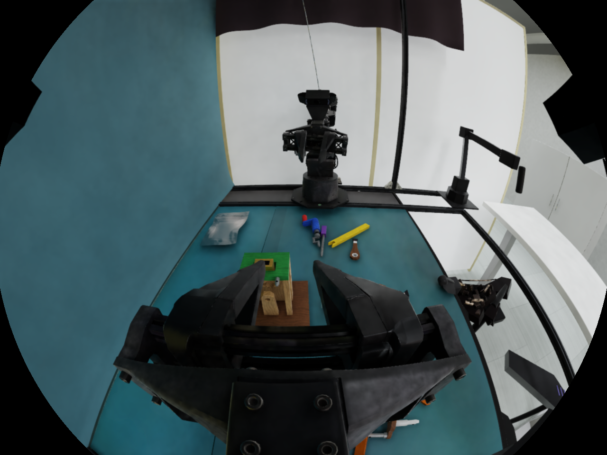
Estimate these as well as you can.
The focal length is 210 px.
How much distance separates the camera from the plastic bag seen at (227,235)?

around 582 millimeters

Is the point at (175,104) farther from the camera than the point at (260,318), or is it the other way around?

the point at (175,104)

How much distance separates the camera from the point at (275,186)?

around 894 millimeters

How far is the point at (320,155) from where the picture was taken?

around 415 millimeters

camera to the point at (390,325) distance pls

around 69 millimeters

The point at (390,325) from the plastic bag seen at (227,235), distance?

around 571 millimeters

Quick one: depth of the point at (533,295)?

around 320 millimeters

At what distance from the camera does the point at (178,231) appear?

around 540 millimeters

